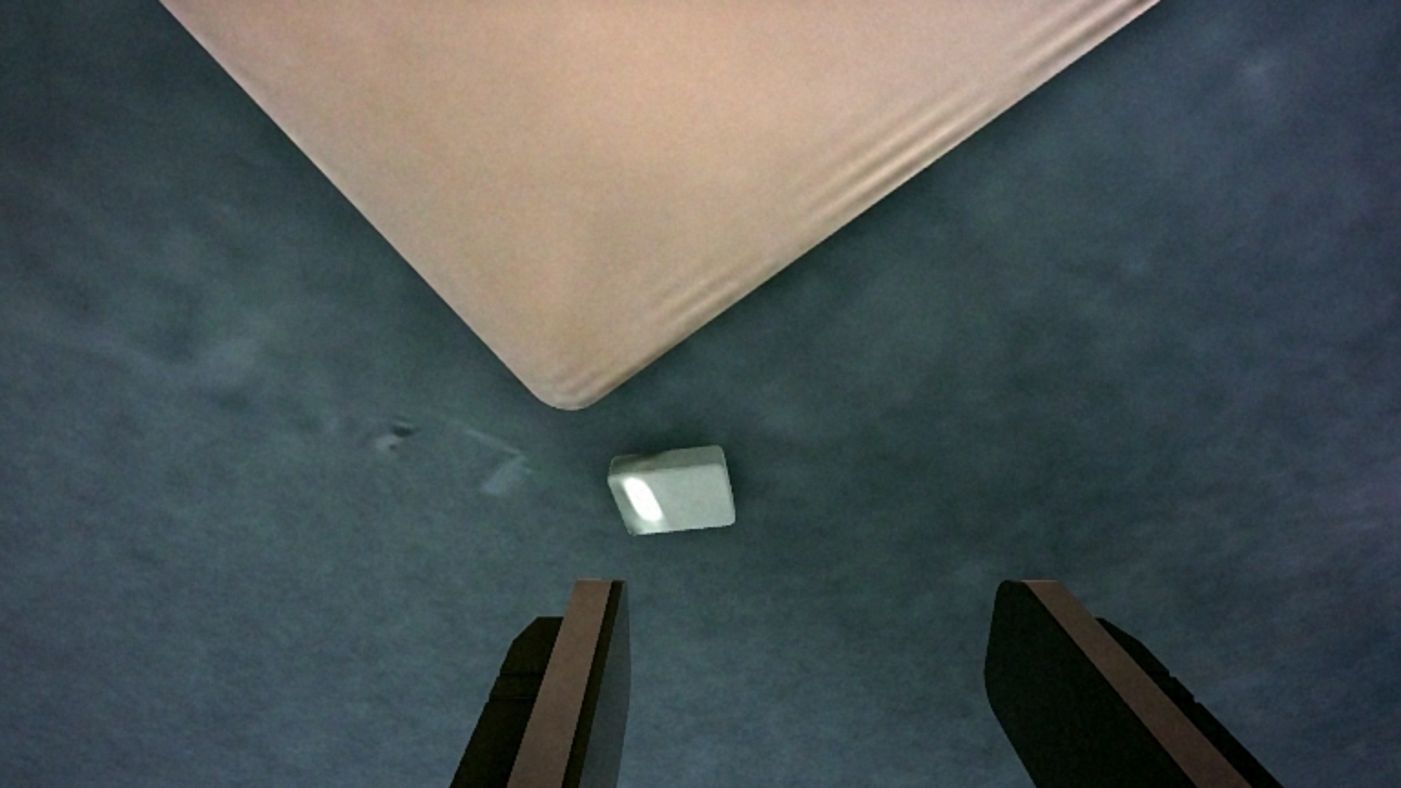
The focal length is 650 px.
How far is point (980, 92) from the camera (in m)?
0.117
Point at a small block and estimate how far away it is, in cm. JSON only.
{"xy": [661, 480], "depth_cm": 16.0}
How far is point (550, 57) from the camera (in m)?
0.113
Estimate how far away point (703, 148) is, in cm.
12.0
